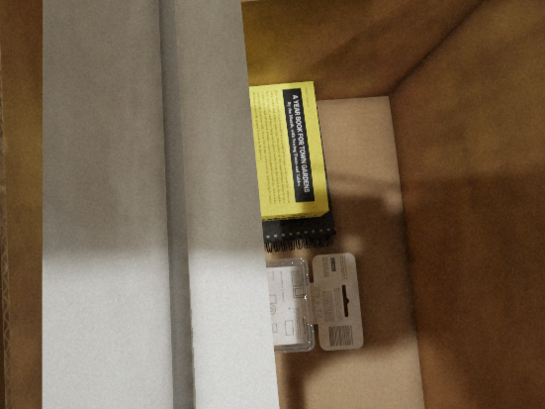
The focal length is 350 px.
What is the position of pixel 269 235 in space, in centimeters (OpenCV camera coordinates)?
(-1.1, 3.6, 38.8)

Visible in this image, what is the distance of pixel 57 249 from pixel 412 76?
0.428 m

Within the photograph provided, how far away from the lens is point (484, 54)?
0.316 metres

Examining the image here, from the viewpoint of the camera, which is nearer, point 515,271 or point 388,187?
point 515,271

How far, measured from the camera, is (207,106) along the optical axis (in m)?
0.043

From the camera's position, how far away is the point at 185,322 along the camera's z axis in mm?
64

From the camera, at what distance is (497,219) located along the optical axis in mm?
312

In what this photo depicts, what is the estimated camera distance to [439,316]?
37.9 cm

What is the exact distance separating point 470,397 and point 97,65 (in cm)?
40.5

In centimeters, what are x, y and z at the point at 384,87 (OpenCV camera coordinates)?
(11.3, -12.7, 43.4)

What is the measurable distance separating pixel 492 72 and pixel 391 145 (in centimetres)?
14.4

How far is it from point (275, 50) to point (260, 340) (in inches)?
12.71

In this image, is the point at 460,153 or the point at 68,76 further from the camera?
the point at 460,153

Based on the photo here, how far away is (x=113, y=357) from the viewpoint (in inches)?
1.56

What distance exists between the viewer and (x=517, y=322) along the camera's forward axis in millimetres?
296

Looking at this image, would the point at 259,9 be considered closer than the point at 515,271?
Yes

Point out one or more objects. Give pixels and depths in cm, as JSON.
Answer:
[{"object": "black spiral notebook", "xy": [318, 226], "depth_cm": 40.1}, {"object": "blister pack", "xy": [287, 304], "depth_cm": 37.0}]

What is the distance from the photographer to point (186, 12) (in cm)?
4.5
